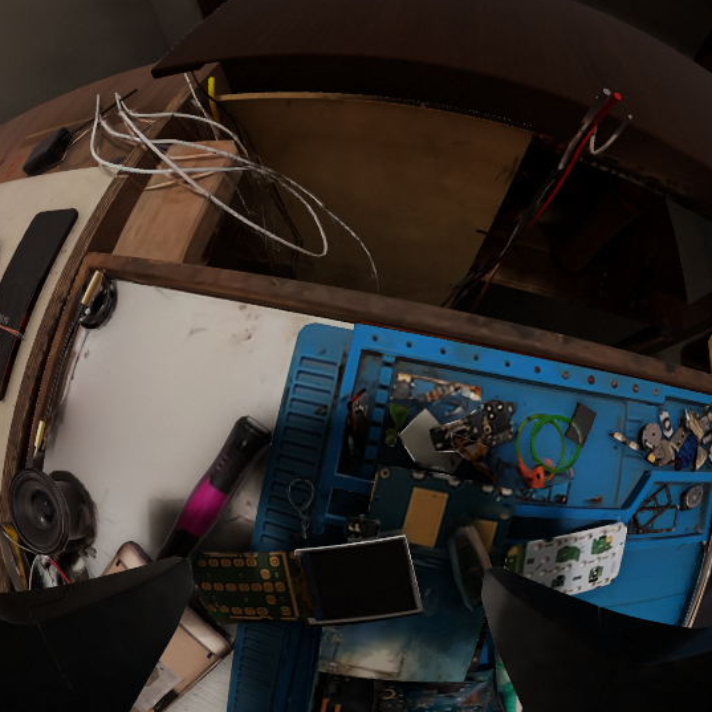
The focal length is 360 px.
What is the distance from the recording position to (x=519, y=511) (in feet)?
0.460

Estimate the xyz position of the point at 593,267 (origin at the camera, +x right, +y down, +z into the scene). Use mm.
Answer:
(440, -162, 550)

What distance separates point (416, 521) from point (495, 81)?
0.345 m

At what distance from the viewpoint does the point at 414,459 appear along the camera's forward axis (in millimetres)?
153

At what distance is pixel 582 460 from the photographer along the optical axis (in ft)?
0.493

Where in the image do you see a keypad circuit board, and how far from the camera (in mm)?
(309, 593), 130 mm

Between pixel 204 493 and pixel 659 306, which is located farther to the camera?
pixel 659 306

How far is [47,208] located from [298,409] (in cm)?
31.3

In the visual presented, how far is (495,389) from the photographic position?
6.38 inches

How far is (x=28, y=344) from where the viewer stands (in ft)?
0.599

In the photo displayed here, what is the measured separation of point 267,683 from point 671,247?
3.141ft

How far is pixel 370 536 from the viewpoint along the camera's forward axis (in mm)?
136

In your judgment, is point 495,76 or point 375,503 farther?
point 495,76

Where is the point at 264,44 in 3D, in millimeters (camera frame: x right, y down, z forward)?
(-96, -315, 259)

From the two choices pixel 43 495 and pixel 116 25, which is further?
pixel 116 25

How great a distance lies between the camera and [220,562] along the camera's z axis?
14.2 cm

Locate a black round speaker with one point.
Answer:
(45,519)

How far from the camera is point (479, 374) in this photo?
0.532 feet

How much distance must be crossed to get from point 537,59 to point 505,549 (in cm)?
42.0
